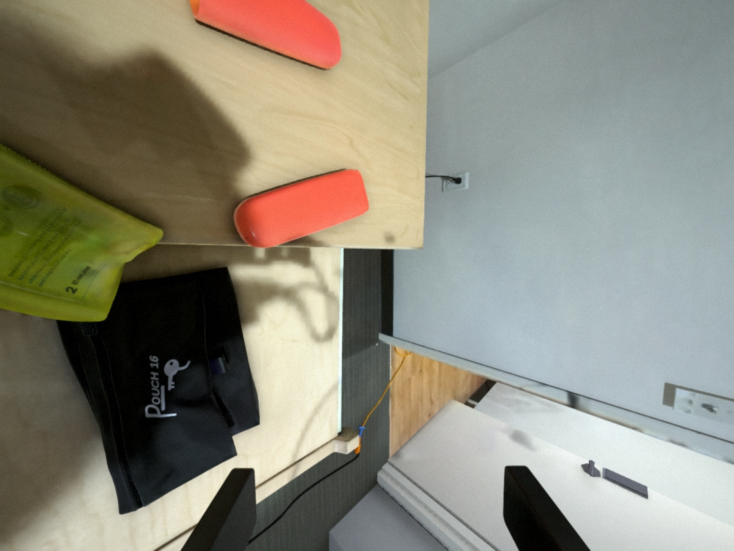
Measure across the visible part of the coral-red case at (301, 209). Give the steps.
Real size ≈ 4.0 cm
Endpoints: (293, 183), (309, 234)
Size in pixels = √((309 - 293)² + (234 - 183)²) = 53 px
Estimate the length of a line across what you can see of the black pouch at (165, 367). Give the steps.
Real size ≈ 16.5 cm
Endpoints: (136, 280), (201, 474)
Size in pixels = √((201 - 136)² + (474 - 280)²) = 205 px
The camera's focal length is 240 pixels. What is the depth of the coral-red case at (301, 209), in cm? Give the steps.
Depth = focal length × real size / size in pixels = 240 × 4.0 / 53 = 18.1 cm
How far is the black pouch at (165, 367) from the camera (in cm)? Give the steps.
Depth = focal length × real size / size in pixels = 240 × 16.5 / 205 = 19.3 cm
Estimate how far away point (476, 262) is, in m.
1.015
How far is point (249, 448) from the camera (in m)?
0.258
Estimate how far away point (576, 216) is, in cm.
78.0
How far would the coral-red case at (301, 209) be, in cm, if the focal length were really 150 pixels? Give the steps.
Depth = focal length × real size / size in pixels = 150 × 4.0 / 53 = 11.3 cm
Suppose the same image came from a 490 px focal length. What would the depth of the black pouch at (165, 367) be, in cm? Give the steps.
Depth = focal length × real size / size in pixels = 490 × 16.5 / 205 = 39.4 cm
